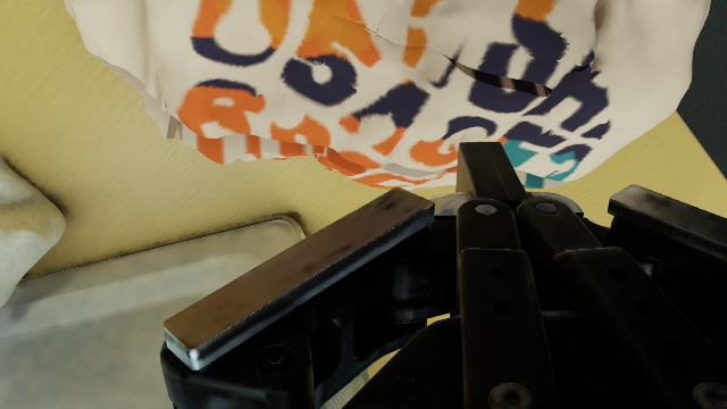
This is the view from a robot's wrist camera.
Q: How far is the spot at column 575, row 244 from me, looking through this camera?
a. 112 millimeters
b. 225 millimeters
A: a. 112 millimeters
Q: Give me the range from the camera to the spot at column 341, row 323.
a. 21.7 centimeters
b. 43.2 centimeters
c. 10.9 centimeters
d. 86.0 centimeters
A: c. 10.9 centimeters
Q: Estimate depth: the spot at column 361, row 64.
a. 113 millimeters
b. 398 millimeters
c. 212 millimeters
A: c. 212 millimeters
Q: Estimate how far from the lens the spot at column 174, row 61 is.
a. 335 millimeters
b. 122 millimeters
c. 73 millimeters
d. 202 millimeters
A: d. 202 millimeters
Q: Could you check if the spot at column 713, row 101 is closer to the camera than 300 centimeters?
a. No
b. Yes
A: b. Yes
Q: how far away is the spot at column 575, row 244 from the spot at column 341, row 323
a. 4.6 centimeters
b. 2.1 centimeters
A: a. 4.6 centimeters
